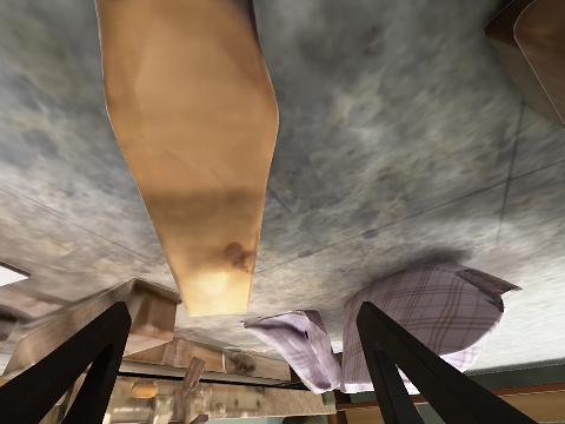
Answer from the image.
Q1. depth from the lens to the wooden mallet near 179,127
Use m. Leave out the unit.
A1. 0.074

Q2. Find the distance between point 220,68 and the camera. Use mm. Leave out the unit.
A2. 69

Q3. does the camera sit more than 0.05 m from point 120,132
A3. yes

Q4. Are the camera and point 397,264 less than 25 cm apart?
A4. no

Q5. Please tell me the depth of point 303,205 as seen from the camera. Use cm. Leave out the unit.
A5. 21.2

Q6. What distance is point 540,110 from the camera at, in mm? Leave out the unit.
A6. 159

